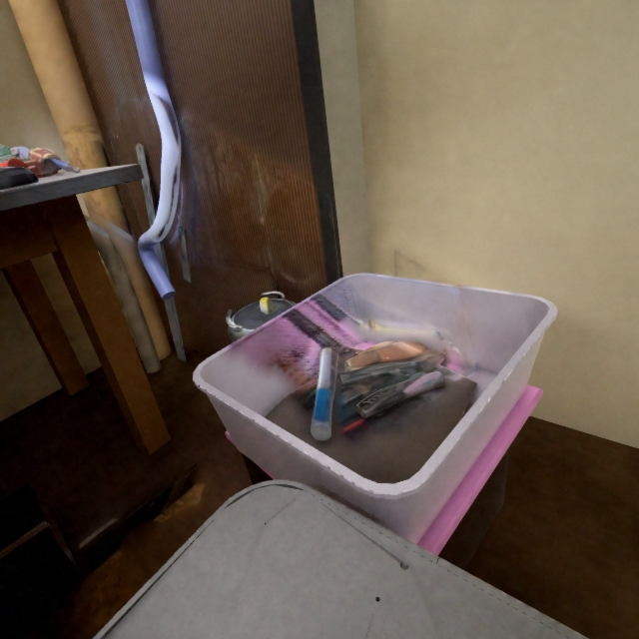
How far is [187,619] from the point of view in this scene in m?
0.225

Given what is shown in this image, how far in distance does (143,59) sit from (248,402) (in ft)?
1.815

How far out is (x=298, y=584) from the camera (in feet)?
0.760

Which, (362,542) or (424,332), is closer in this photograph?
(362,542)

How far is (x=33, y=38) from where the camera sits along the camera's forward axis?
26.97 inches

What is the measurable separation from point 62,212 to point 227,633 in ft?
1.708

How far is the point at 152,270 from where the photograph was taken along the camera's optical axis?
2.649ft

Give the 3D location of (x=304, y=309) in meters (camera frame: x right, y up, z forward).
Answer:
(-0.021, 0.014, 0.512)

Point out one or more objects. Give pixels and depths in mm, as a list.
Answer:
- pale cylinder (145, 335): 888 mm
- pink slab (458, 502): 348 mm
- white plastic tube (169, 117): 635 mm
- wooden pole (69, 80): 723 mm

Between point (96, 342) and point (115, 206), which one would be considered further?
point (115, 206)

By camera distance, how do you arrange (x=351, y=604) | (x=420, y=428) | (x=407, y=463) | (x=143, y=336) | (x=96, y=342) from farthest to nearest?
(x=143, y=336), (x=96, y=342), (x=420, y=428), (x=407, y=463), (x=351, y=604)

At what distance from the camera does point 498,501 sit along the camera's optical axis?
47.8 cm

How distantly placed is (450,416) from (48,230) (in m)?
0.558

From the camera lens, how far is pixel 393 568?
0.760ft

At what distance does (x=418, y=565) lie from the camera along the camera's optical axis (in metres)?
0.232

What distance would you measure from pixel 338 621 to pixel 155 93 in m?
0.722

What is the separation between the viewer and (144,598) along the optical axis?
0.239 metres

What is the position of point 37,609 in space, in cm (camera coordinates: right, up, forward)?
(-34.1, -35.1, 46.5)
